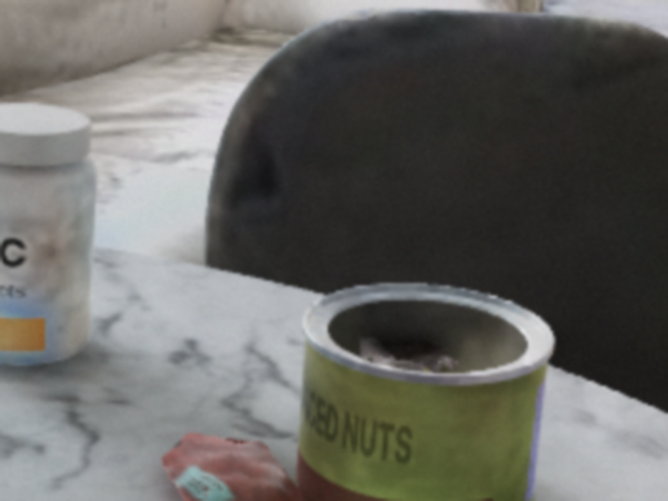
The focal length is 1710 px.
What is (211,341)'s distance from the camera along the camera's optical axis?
2.366ft

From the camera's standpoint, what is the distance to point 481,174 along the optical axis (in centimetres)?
122.0

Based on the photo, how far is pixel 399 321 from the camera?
0.625 meters

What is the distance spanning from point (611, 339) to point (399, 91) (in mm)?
251

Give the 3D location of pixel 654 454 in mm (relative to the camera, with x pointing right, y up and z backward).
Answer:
(122, -78, -646)

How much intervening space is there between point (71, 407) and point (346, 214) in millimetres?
560

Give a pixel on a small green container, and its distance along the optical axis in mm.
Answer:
(436, 387), 544 mm

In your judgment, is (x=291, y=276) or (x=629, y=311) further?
(x=629, y=311)

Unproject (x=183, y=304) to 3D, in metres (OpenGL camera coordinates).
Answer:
(-0.066, -0.024, -0.760)

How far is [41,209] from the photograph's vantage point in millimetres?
660

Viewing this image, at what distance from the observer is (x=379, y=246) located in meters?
1.207

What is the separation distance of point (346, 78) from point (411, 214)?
109 millimetres

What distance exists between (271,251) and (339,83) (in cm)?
12.4

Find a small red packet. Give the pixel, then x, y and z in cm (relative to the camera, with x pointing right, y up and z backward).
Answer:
[248,474], at (-2.9, -7.6, -58.7)

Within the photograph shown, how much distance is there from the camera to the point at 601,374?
1.266 m

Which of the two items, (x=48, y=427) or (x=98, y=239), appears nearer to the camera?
(x=48, y=427)

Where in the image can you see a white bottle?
(23, 156)

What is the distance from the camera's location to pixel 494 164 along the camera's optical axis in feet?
4.006

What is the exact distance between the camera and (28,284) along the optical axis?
669mm

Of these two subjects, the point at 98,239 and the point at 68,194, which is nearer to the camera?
the point at 68,194
